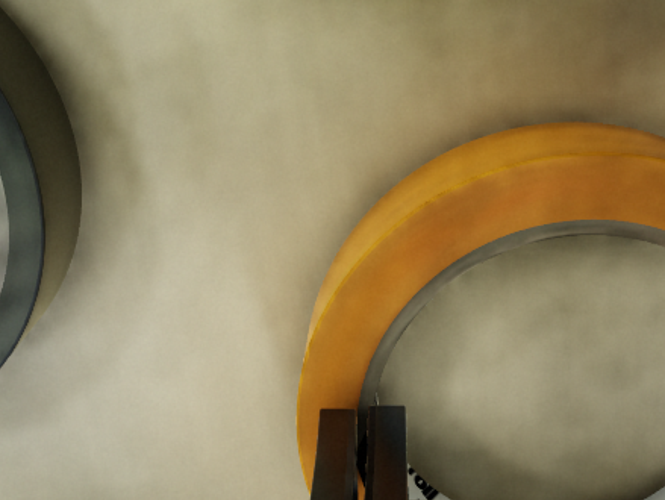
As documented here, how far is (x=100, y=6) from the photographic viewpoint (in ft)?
0.641

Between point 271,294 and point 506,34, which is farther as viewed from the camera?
point 271,294

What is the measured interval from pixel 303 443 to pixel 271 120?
0.062m

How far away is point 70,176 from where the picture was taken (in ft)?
0.651

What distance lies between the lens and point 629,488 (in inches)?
8.85

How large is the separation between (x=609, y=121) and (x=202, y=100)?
0.078 meters

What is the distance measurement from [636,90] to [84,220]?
111 mm

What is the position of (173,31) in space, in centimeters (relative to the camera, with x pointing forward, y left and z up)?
(19.6, 3.0, 4.1)

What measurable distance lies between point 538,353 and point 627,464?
34 mm

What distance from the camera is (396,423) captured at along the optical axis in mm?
182

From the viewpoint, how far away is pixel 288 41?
0.196m

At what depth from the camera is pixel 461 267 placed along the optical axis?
18.3 centimetres

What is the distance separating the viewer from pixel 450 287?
0.211 metres

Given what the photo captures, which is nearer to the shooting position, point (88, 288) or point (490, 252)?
point (490, 252)

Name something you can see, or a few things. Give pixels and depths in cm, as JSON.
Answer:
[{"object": "orange masking tape", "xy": [377, 293], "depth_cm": 18.5}, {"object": "dark grey tape", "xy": [9, 84], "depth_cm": 18.1}]

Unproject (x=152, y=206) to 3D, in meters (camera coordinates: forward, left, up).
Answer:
(0.208, 0.036, 0.009)

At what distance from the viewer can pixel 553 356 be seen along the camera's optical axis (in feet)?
0.705
